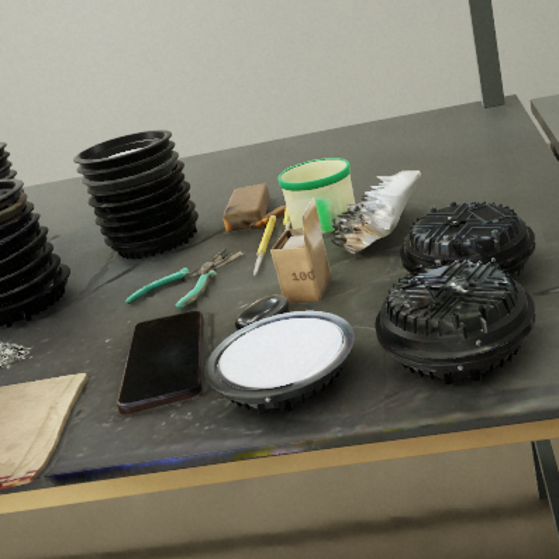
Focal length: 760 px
(1) Tell me which of the spot at pixel (144, 328) and the spot at pixel (294, 176) sits nearer to the lens.
Solution: The spot at pixel (144, 328)
(2) Please report the distance between the lens and the black phone seen at (171, 351).
Solution: Roughly 79.4 centimetres
(3) The spot at pixel (296, 400) closer than the spot at pixel (265, 309)? Yes or no?
Solution: Yes
(4) How much distance separates the camera from the spot at pixel (73, 200)?
Solution: Roughly 145.8 centimetres
